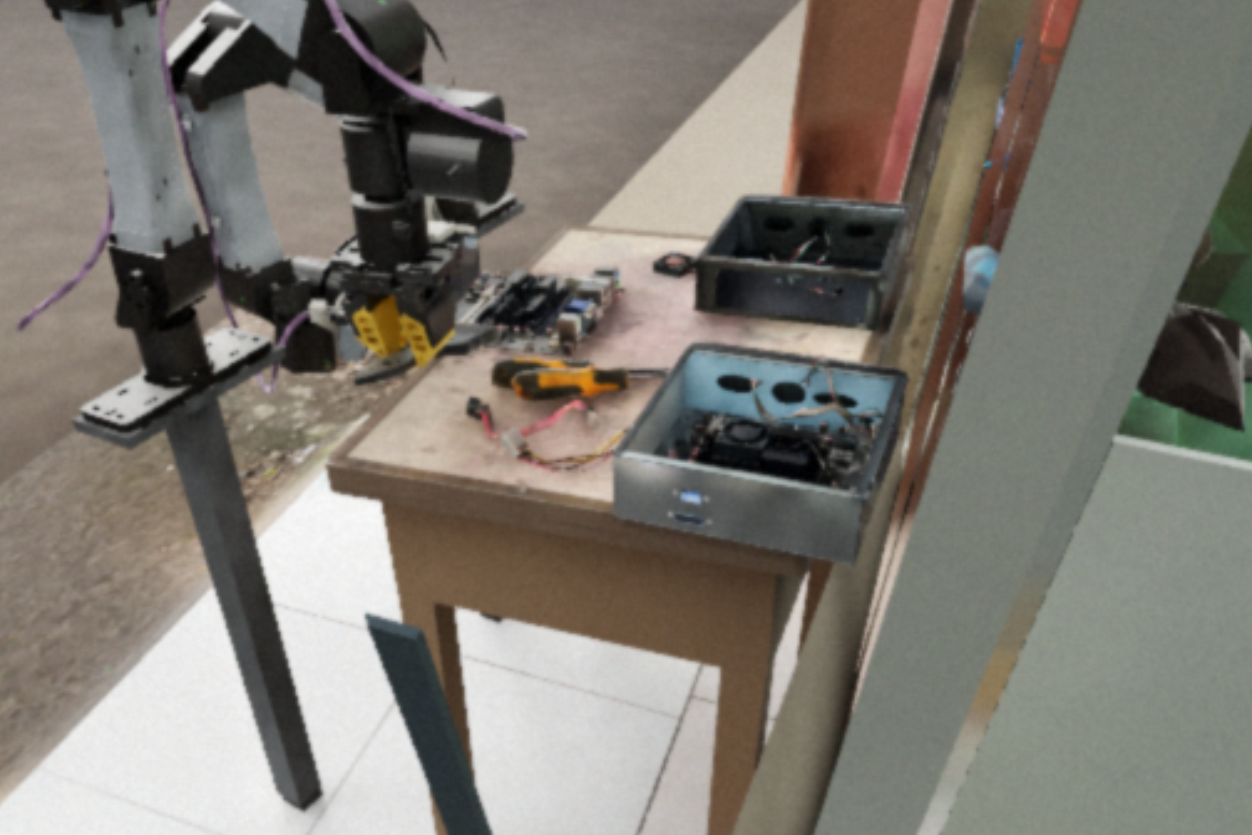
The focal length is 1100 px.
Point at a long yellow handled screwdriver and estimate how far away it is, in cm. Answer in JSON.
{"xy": [570, 383], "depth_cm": 102.9}
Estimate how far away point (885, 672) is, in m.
0.32
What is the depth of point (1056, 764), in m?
0.45
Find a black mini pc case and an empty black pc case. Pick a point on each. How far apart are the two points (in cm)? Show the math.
Black mini pc case: pixel (756, 431), depth ≈ 89.6 cm
Empty black pc case: pixel (838, 249), depth ≈ 125.8 cm
Gap in the image plane ≈ 31.1 cm
Depth gap = 125.8 - 89.6 = 36.2 cm
Total distance = sqrt(gap in the image plane^2 + depth gap^2) = sqrt(31.1^2 + 36.2^2) = 47.7 cm
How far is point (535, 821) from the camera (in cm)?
145.5
